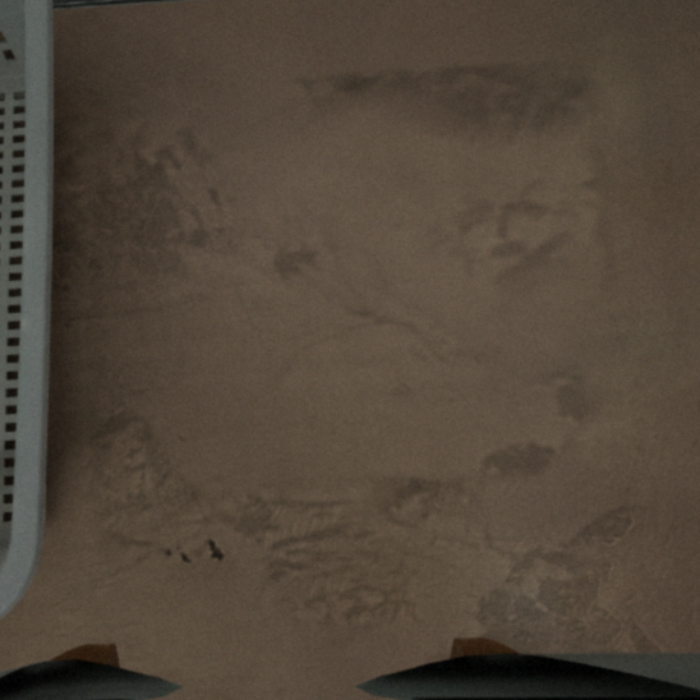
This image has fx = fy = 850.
> Are the gripper fingertips closer than 20 centimeters to the surface at (645, 345)? Answer yes or no.
no
> how far the surface at (194, 325) from gripper fingers
No need to be exact. Tell me briefly.
About 36 centimeters straight-line.
> Is the tool tip left of the surface at (401, 662)? Answer yes or no.
yes
> Forward gap along the tool axis between gripper tips and the surface at (401, 662)? No need to be exact. Answer in a sentence.
I'd say 18 centimeters.
